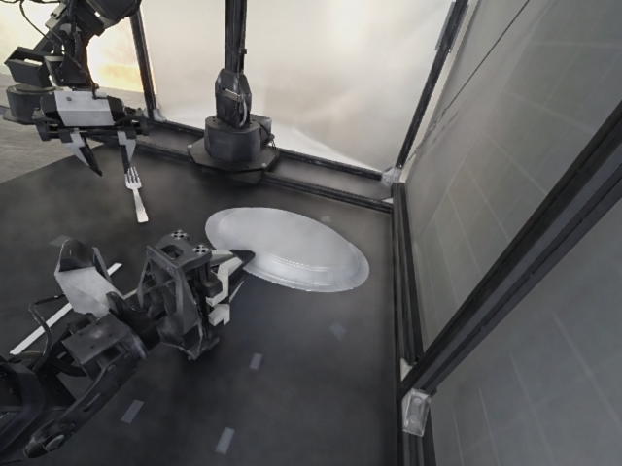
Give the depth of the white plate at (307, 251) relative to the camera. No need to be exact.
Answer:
39 centimeters.
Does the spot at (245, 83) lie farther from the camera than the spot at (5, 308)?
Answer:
Yes.
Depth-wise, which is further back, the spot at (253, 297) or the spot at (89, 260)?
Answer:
The spot at (253, 297).
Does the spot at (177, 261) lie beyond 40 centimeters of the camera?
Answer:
No.
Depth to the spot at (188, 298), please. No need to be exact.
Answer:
24 centimeters.
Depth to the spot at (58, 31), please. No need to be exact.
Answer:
37 centimeters.
